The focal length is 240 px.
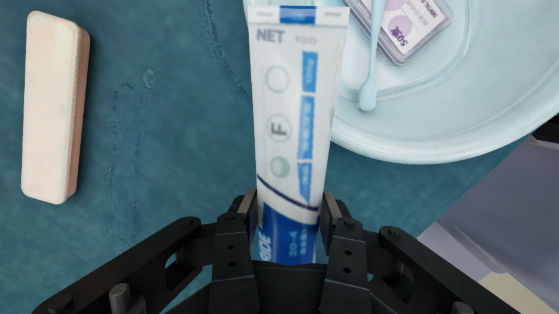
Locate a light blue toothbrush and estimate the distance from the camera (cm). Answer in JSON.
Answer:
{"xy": [378, 5], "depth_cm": 21.4}

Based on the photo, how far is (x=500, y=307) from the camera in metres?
0.07

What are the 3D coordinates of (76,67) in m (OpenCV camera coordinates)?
(-0.210, -0.094, 0.257)

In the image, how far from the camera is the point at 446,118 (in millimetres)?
218

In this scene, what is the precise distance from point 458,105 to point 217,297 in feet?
0.85

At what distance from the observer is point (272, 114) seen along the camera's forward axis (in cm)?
12.9

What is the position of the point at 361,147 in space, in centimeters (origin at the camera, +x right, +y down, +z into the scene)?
(6.2, -0.7, 18.3)

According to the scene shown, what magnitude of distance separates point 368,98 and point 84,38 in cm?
29.9

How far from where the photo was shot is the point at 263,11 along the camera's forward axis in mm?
129

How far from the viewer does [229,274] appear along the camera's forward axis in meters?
0.07

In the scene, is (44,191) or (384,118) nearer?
(384,118)

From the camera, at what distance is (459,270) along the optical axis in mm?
84

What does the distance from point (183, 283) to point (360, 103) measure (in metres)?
0.21

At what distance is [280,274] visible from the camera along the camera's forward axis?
81 mm

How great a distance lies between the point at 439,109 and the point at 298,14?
7.07 inches

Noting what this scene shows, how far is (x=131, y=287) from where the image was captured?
0.260ft

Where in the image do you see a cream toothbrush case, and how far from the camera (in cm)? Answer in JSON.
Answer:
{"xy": [78, 134], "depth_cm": 28.8}

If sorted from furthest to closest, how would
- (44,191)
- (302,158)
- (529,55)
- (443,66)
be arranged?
(44,191) > (443,66) > (529,55) > (302,158)

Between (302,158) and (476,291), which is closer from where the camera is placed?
(476,291)
